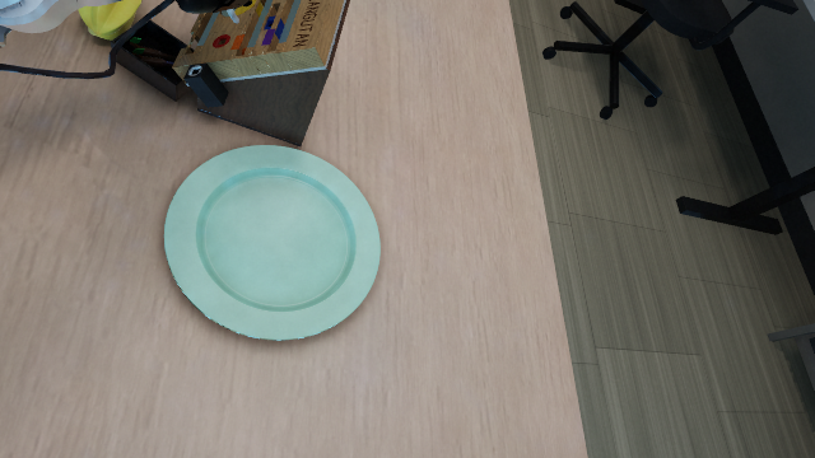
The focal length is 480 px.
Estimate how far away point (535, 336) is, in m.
0.677
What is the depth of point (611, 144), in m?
2.095
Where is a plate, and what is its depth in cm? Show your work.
Position in the image: (224, 222)
Endpoints: (197, 167), (346, 316)
Size in pixels = sqrt((346 - 197)^2 + (316 - 167)^2) = 211 px
Physical size: about 24.5 cm
Depth = focal length * physical size / size in pixels = 480 * 24.5 / 211 = 55.7 cm
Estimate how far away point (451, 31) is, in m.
0.884
